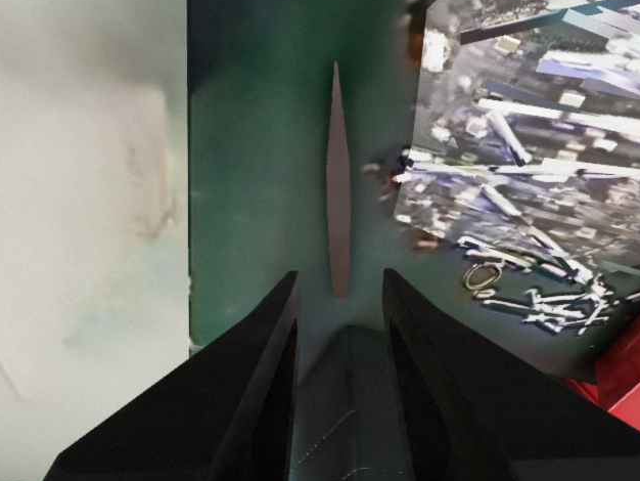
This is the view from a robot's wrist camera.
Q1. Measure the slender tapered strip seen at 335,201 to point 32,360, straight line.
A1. 1.972 m.

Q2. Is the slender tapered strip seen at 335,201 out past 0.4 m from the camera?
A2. No.

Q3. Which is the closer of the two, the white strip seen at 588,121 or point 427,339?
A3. Point 427,339.

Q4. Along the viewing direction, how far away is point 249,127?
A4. 0.136 m.

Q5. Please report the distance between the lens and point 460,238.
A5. 0.169 m.

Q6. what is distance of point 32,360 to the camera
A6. 1.618 m.

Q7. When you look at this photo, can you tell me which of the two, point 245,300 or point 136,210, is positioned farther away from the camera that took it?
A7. Point 136,210.

